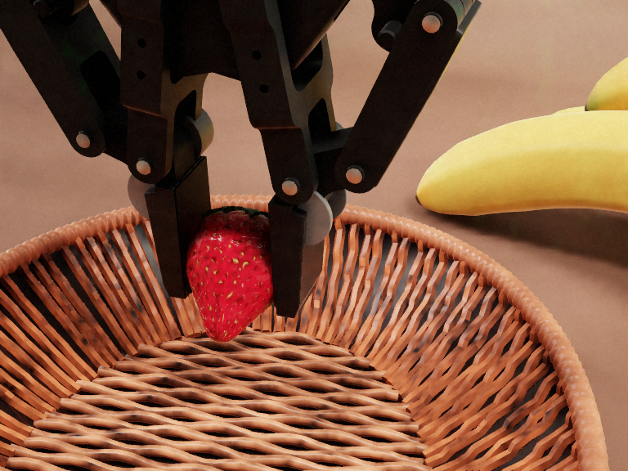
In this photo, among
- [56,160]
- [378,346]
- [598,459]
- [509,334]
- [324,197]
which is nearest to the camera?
[598,459]

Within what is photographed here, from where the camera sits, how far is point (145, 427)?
0.338 metres

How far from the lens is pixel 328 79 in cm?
30.8

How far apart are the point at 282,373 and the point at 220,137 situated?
0.631 ft

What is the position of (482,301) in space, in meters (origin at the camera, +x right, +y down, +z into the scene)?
(0.055, 0.022, 0.363)

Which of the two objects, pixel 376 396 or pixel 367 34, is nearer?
pixel 376 396

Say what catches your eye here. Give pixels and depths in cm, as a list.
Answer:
- red strawberry (233,248): 31.7 cm

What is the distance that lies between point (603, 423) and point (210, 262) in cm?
13.5

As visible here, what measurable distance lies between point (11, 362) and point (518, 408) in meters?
0.157

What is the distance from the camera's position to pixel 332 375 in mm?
360

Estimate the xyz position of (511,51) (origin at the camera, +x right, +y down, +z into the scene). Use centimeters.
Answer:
(11.2, -10.4, 62.9)

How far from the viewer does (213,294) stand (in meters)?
0.318

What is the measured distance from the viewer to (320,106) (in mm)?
308

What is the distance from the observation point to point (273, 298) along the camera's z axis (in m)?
0.326

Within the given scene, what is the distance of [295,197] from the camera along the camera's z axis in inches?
11.88

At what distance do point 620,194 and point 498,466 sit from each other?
13.2 centimetres

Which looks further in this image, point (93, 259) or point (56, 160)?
point (56, 160)

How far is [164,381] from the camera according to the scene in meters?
0.357
